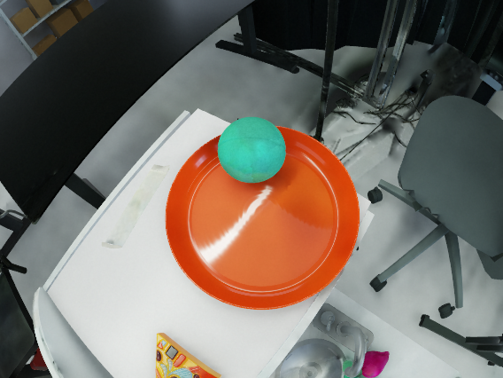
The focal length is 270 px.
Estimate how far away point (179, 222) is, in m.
0.266
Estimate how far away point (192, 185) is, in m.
0.282
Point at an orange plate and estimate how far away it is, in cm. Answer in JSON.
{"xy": [248, 248], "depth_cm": 24.7}
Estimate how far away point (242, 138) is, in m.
0.223
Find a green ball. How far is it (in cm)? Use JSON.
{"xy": [261, 154], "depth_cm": 22.2}
